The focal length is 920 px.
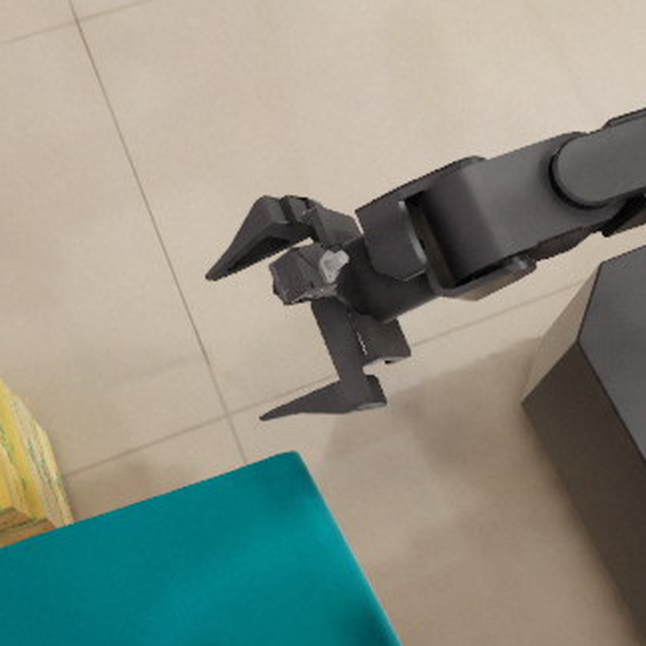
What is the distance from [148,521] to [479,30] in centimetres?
89.0

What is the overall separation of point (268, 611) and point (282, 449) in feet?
1.324

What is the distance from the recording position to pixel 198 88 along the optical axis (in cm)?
122.8

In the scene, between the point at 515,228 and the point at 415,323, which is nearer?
the point at 515,228

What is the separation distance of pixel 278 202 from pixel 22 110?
2.424 feet

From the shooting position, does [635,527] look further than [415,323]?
No

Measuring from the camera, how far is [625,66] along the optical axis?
4.179 feet

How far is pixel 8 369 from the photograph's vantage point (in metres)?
1.075

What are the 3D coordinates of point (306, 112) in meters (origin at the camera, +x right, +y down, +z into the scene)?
(-0.023, -0.279, 1.223)

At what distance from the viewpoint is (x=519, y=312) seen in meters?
1.134

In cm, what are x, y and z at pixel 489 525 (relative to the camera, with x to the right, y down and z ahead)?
(18.6, 22.6, 103.8)

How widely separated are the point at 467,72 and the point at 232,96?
321mm

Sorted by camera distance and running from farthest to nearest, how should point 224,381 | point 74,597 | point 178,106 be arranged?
point 178,106 > point 224,381 > point 74,597

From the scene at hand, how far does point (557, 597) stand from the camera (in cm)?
101.4

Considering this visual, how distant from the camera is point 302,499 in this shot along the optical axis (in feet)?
2.260

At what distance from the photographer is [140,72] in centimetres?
123.3

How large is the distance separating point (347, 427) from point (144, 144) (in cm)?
45.6

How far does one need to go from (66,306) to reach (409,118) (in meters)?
0.507

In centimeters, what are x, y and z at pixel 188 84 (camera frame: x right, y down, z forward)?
(-18.0, -31.9, 123.0)

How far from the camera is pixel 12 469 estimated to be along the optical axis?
80.4 cm

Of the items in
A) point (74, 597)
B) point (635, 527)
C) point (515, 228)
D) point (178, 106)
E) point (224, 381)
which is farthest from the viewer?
point (178, 106)

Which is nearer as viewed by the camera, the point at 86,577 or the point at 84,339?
the point at 86,577

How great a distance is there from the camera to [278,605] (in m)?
0.660
